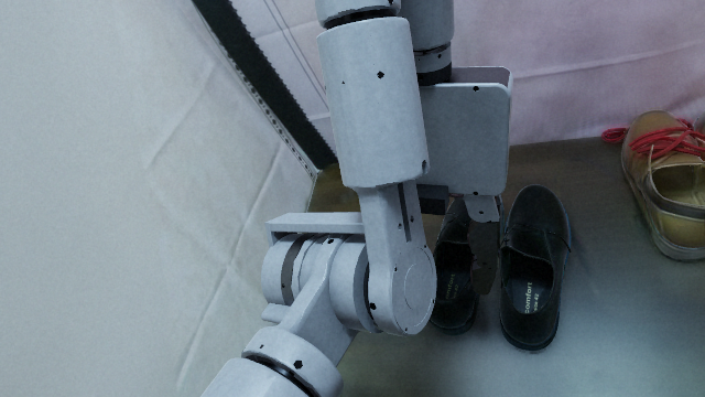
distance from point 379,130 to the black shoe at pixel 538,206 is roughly 464 millimeters
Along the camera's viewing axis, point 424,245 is 394 millimeters out.
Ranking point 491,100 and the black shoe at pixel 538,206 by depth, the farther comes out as the black shoe at pixel 538,206.
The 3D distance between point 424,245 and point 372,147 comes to 116 millimeters.
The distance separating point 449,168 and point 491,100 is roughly 86 millimeters.
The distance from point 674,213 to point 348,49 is 536 millimeters.
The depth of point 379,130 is 322 millimeters.
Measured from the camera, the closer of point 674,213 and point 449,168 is point 449,168.
